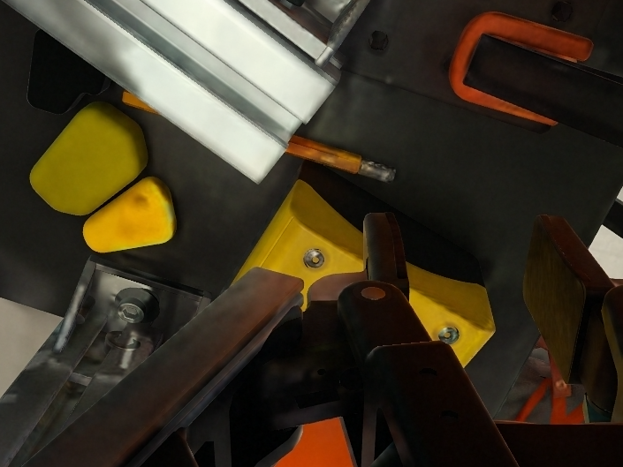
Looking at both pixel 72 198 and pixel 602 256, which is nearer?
pixel 72 198

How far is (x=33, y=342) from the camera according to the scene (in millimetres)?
1241

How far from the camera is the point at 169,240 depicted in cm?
28.4

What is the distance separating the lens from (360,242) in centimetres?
22.7

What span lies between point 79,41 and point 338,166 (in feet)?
0.321

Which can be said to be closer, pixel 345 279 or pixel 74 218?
pixel 345 279

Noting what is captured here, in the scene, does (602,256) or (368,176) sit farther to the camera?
(602,256)

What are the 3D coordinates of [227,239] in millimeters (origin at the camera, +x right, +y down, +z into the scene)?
(-33, 2, 281)

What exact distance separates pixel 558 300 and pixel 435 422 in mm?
70

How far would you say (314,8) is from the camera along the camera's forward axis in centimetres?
22.5

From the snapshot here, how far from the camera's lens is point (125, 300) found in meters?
0.286

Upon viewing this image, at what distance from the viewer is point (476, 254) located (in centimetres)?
27.5

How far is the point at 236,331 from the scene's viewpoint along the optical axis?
108 millimetres

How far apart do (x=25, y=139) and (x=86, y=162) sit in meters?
0.034

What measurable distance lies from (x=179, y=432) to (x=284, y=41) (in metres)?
0.131

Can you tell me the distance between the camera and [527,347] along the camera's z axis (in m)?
0.290

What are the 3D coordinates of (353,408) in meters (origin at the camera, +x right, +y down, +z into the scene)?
(0.007, 0.031, 0.128)
